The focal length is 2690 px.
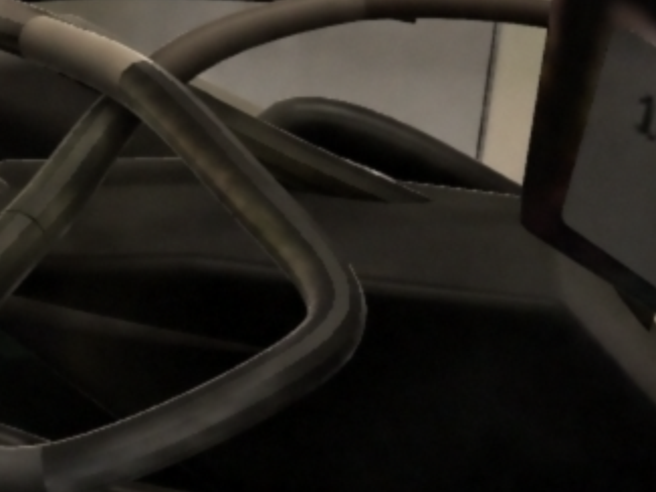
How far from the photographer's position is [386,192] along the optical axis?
454 millimetres

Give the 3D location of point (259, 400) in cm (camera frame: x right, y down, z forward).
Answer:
(-0.9, 2.0, 35.2)

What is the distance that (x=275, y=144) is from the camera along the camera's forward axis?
1.480ft

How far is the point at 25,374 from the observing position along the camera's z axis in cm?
47.2

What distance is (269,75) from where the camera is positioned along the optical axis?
1.082 meters

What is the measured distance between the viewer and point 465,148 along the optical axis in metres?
1.092

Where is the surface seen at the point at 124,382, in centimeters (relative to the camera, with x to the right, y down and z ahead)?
(-3.2, 2.2, 42.8)

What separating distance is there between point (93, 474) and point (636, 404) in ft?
0.366

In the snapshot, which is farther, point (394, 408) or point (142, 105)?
point (394, 408)

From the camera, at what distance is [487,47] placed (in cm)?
107.6

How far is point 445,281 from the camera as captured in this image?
1.394ft

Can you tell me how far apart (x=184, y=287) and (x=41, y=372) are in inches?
2.43

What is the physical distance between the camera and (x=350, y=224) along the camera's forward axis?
0.442 m

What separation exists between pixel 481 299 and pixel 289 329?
30mm

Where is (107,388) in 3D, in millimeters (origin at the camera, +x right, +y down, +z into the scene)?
(-35, 23, 428)

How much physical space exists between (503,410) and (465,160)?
58 millimetres

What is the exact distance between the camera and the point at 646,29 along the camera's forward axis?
1.225ft

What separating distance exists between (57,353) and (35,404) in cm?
3.8

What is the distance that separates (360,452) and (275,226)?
0.071 m
